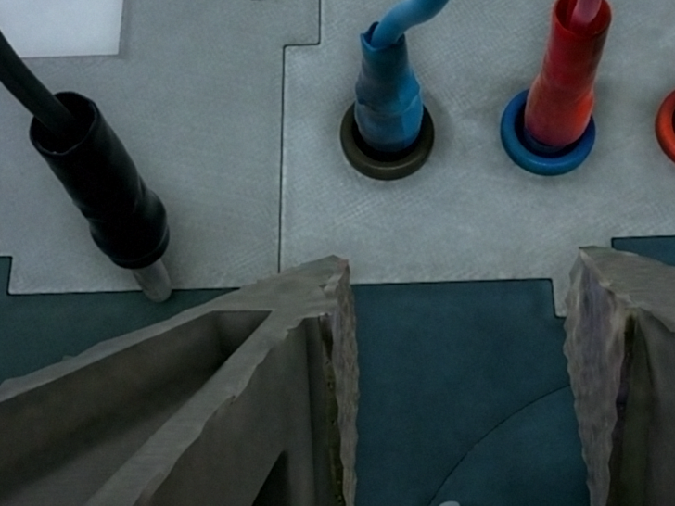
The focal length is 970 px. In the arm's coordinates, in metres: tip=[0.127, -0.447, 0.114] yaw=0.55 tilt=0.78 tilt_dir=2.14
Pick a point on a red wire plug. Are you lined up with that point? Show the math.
Red wire plug: pixel (568, 99)
Spot straight below the gripper: (451, 385)
Error right in the picture ≈ 0.016 m
Error up in the picture ≈ 0.034 m
Picture right, in the arm's axes = (cos(yaw), sin(yaw)) = (cos(0.55), sin(0.55)) = (0.853, 0.523)
Picture up, in the arm's axes = (-sin(yaw), cos(yaw)) = (-0.523, 0.853)
Move = error right · picture right + error up · picture up = 0.016 · (0.853, 0.523) + 0.034 · (-0.523, 0.853) = (-0.004, 0.037) m
Target = tip + move = (0.127, -0.447) + (-0.004, 0.037) = (0.123, -0.410) m
Length of the move = √((-0.004)² + 0.037²) = 0.037 m
Lined up (within 0.02 m)? 0.037 ≥ 0.02, so no
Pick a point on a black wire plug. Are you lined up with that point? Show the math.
Black wire plug: pixel (120, 208)
Spot straight below the gripper: (451, 385)
Error right in the picture ≈ -0.036 m
Error up in the picture ≈ 0.014 m
Picture right, in the arm's axes = (cos(yaw), sin(yaw)) = (cos(0.55), sin(0.55)) = (0.853, 0.523)
Picture up, in the arm's axes = (-sin(yaw), cos(yaw)) = (-0.523, 0.853)
Move = error right · picture right + error up · picture up = -0.036 · (0.853, 0.523) + 0.014 · (-0.523, 0.853) = (-0.038, -0.007) m
Target = tip + move = (0.127, -0.447) + (-0.038, -0.007) = (0.089, -0.454) m
Length of the move = √((-0.038)² + (-0.007)²) = 0.039 m
Lined up (within 0.02 m)? 0.039 ≥ 0.02, so no
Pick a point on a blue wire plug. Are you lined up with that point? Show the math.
Blue wire plug: pixel (375, 118)
Spot straight below the gripper: (451, 385)
Error right in the picture ≈ -0.009 m
Error up in the picture ≈ 0.033 m
Picture right, in the arm's axes = (cos(yaw), sin(yaw)) = (cos(0.55), sin(0.55)) = (0.853, 0.523)
Picture up, in the arm's axes = (-sin(yaw), cos(yaw)) = (-0.523, 0.853)
Move = error right · picture right + error up · picture up = -0.009 · (0.853, 0.523) + 0.033 · (-0.523, 0.853) = (-0.025, 0.023) m
Target = tip + move = (0.127, -0.447) + (-0.025, 0.023) = (0.102, -0.424) m
Length of the move = √((-0.025)² + 0.023²) = 0.034 m
Lined up (within 0.02 m)? 0.034 ≥ 0.02, so no
